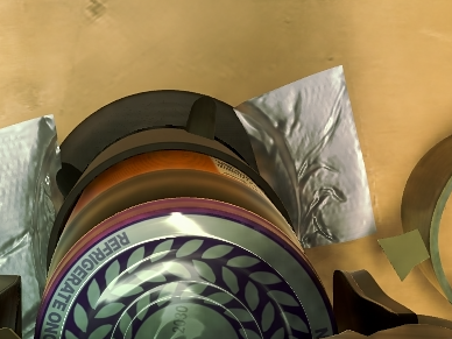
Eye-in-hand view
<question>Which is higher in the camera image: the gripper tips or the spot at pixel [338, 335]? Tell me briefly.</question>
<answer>In the camera image, the gripper tips appear higher than the spot at pixel [338, 335].</answer>
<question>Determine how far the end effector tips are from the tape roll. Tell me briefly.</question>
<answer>I estimate 0.109 m.</answer>
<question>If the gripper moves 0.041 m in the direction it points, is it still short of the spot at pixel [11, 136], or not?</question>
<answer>Yes.</answer>
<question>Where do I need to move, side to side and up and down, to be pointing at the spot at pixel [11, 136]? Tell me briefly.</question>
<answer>Move the gripper 0.064 m left and 0.037 m up.</answer>
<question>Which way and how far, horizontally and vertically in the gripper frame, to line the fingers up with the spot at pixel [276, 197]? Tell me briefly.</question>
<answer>Go 0.032 m right and 0.024 m up.</answer>
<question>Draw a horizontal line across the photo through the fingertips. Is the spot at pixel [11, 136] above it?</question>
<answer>Yes.</answer>
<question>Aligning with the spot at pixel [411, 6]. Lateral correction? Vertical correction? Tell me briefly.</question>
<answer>I'd say 0.097 m right and 0.089 m up.</answer>
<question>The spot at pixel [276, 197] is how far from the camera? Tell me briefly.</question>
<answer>The spot at pixel [276, 197] sits about 0.210 m away.</answer>
